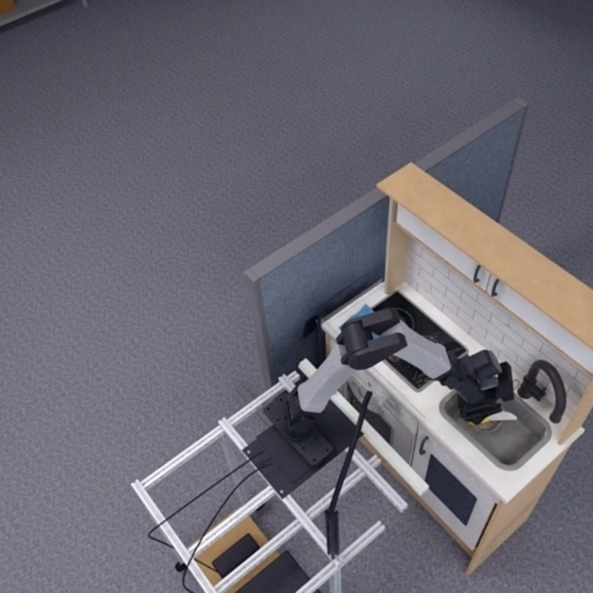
More than 3.1m between the camera and the tap spout located at <558, 383>? (Y/N) N.
What distance separates the door located at <446, 495> from the camera in meters? Round it. 1.9
How far into the scene is pixel <277, 409>, counting from the camera in meters? Round it. 1.7
